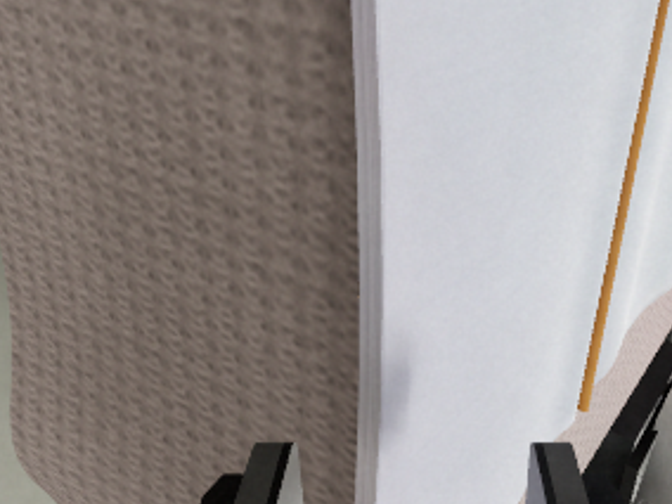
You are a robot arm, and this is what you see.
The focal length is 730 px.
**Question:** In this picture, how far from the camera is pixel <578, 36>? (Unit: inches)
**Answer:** 6.5 inches

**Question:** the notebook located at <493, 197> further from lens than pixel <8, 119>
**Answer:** no

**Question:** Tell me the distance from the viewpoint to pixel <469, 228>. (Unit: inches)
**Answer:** 6.0 inches

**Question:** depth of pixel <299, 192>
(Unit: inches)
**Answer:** 6.6 inches

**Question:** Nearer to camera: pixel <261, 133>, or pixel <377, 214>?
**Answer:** pixel <377, 214>

